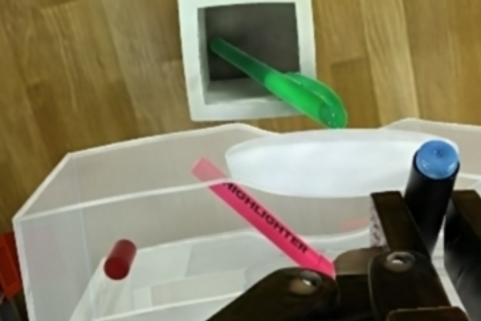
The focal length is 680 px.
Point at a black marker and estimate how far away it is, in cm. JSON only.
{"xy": [429, 162], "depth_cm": 14.3}
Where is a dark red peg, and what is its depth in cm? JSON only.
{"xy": [123, 260], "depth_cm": 31.1}
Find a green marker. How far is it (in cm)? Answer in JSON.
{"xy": [228, 51], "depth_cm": 40.6}
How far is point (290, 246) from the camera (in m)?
0.325
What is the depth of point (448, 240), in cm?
15.8
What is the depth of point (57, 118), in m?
0.451
